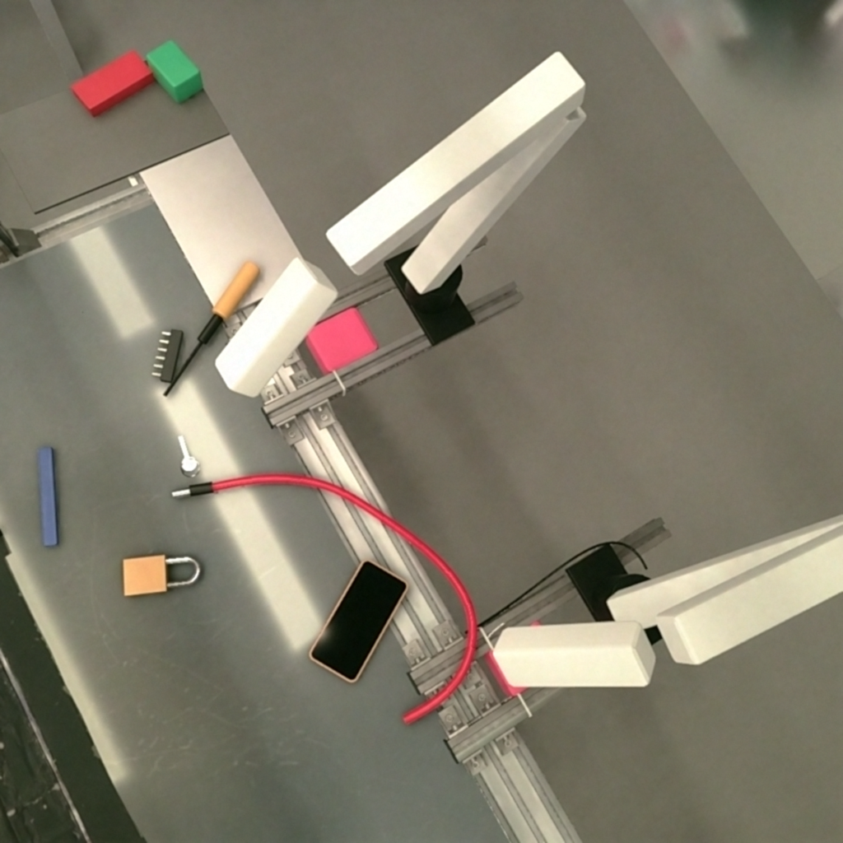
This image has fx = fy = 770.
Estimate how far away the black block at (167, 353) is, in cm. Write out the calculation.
Real size ≈ 7.6 cm
Edge pixels: (161, 381), (173, 329)
Size in the image = sqrt((173 - 161)^2 + (381 - 329)^2) = 53 px
Depth = focal length * real size / size in the image = 770 * 7.6 / 53 = 110.4 cm
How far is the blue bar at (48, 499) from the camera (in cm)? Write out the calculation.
Real size ≈ 13.0 cm
Edge pixels: (45, 447), (51, 546)
Size in the image = sqrt((51 - 45)^2 + (546 - 447)^2) = 99 px
Depth = focal length * real size / size in the image = 770 * 13.0 / 99 = 101.1 cm
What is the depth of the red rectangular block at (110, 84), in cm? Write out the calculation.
Real size ≈ 11.2 cm
Edge pixels: (80, 103), (145, 64)
Size in the image = sqrt((145 - 80)^2 + (103 - 64)^2) = 76 px
Depth = focal length * real size / size in the image = 770 * 11.2 / 76 = 113.5 cm
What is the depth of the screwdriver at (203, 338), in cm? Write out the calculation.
Real size ≈ 22.3 cm
Edge pixels: (164, 396), (254, 264)
Size in the image = sqrt((254 - 164)^2 + (396 - 264)^2) = 160 px
Depth = focal length * real size / size in the image = 770 * 22.3 / 160 = 107.3 cm
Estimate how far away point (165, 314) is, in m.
1.077
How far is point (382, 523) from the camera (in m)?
1.061
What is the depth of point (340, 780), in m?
0.968
